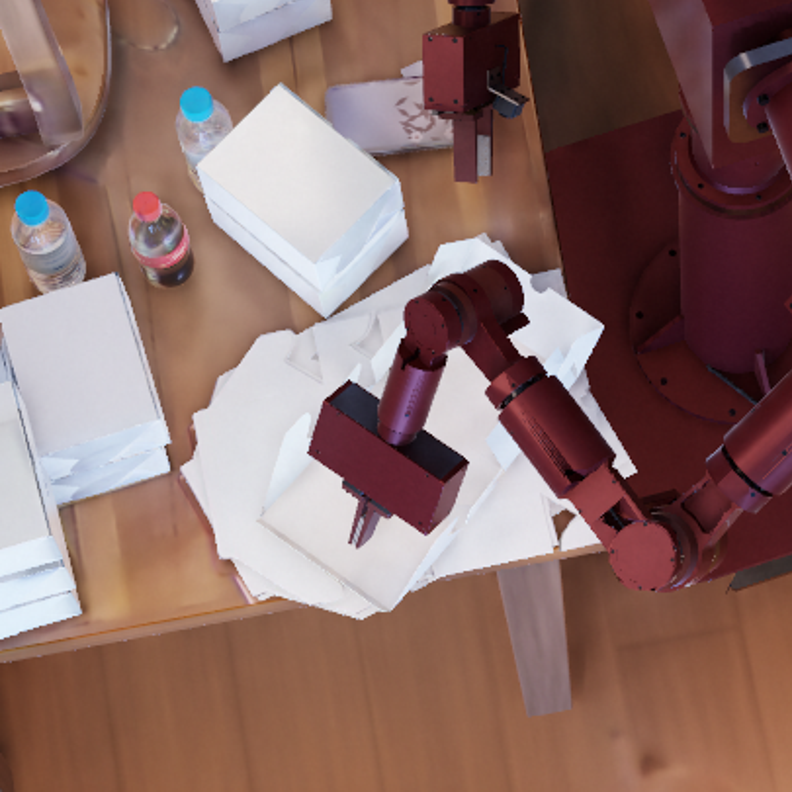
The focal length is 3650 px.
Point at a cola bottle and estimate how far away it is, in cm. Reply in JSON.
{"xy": [173, 268], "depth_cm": 363.1}
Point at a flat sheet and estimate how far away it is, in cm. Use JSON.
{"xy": [415, 282], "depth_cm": 367.6}
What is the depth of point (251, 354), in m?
3.64
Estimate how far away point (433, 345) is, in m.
3.29
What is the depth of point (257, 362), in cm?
364.1
